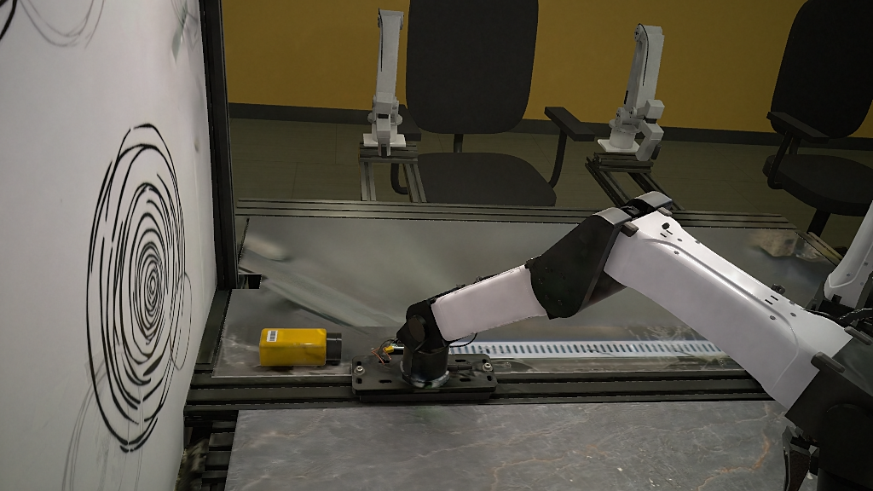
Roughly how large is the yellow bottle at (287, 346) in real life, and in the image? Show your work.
Physical span ≈ 9.0 cm
Edge pixels: (259, 346), (325, 346)
Span in pixels = 325 − 259 = 66 px
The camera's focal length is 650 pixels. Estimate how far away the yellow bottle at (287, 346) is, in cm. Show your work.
Depth = focal length × physical span / span in pixels = 650 × 9.0 / 66 = 88.6 cm
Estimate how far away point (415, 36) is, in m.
2.167
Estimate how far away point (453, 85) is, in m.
2.263
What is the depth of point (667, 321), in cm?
110.5
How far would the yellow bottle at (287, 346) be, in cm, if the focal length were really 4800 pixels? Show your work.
Depth = focal length × physical span / span in pixels = 4800 × 9.0 / 66 = 654.5 cm
